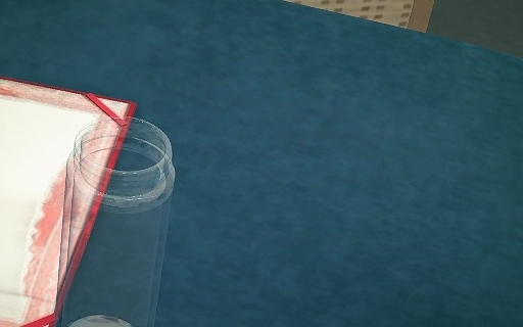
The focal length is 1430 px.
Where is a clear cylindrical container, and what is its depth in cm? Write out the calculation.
Pixel: (116, 250)
Endpoints: (62, 219), (167, 227)
Size in pixels = √((167 − 62)² + (227 − 219)²) = 105 px
Physical size ≈ 6.6 cm
Depth = focal length × physical size ÷ size in pixels = 1430 × 6.6 ÷ 105 = 89.9 cm
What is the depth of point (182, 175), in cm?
116.6
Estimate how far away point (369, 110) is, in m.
1.279
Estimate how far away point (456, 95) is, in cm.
132.0
